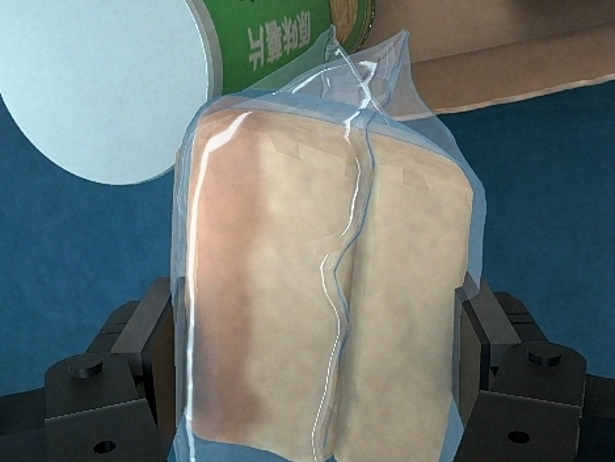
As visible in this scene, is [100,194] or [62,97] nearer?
[62,97]

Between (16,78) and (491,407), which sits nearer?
(491,407)

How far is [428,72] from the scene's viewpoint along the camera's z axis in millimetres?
354

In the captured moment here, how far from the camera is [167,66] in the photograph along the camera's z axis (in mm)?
220

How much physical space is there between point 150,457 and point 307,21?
0.240m

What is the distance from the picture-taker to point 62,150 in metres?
0.242

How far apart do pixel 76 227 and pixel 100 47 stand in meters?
0.304

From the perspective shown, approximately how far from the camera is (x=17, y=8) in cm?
22.8

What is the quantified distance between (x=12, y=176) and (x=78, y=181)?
0.050m

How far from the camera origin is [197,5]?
21.4 centimetres

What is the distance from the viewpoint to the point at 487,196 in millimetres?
418

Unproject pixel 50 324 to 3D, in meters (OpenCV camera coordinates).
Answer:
(-0.184, 0.067, 0.546)

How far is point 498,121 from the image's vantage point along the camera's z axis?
0.402 metres

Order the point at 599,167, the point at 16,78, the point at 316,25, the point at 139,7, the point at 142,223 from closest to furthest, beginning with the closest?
1. the point at 139,7
2. the point at 16,78
3. the point at 316,25
4. the point at 599,167
5. the point at 142,223

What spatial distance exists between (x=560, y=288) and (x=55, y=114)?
0.975ft

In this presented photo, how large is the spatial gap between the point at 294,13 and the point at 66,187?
0.271 metres

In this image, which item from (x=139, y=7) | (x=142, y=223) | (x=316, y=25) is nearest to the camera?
(x=139, y=7)

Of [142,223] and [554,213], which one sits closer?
[554,213]

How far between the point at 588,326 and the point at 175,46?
0.308 meters

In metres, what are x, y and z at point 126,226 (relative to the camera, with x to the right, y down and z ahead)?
(-0.118, -0.003, 0.497)

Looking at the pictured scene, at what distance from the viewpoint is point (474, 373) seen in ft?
0.411

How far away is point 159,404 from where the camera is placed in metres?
0.126

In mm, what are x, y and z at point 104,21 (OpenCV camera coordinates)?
(-59, -61, 221)
